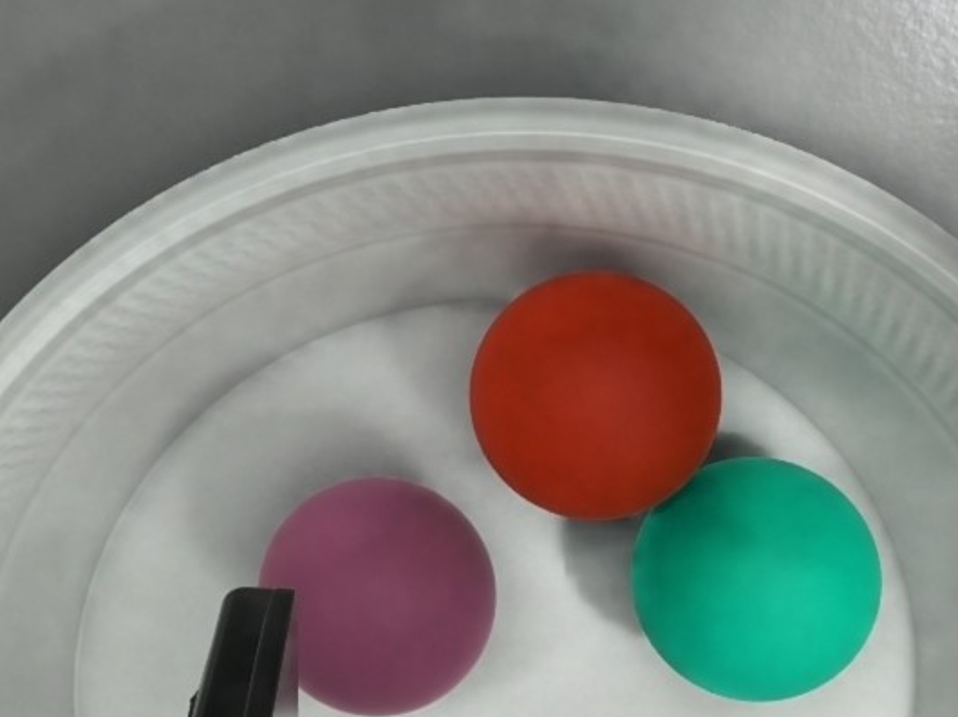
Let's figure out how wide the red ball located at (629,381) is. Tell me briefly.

Roughly 1.5 inches.

